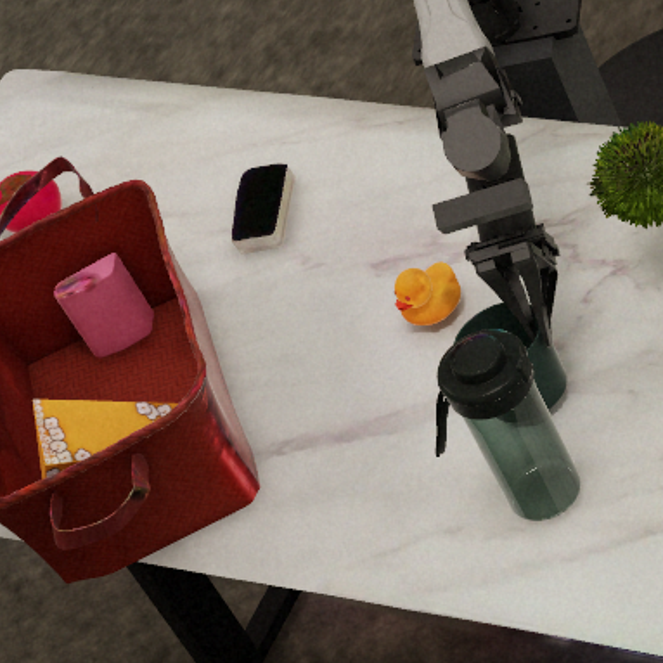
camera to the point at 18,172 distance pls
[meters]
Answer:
3.13
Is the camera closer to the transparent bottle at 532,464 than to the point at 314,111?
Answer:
Yes.
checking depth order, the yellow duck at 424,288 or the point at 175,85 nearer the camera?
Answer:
yellow duck at 424,288
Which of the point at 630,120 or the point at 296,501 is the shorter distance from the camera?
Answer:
point at 296,501
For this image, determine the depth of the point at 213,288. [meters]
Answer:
2.96
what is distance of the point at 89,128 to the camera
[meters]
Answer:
3.23
